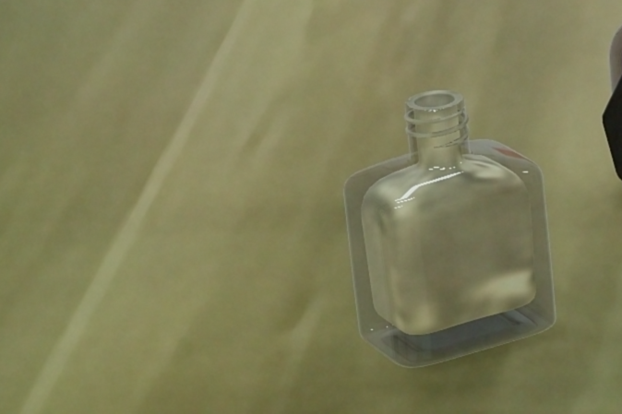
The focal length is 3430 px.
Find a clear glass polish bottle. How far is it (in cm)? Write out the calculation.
Position in the image: (492, 275)
Edge pixels: (432, 91), (462, 355)
Span in pixels = sqrt((462 - 432)**2 + (355 - 91)**2) = 266 px
Actual span ~ 5.0 cm
Depth = focal length * actual span / span in pixels = 3430 * 5.0 / 266 = 64.5 cm
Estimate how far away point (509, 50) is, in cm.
82.3
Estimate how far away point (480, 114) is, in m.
0.780
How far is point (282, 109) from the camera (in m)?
0.796
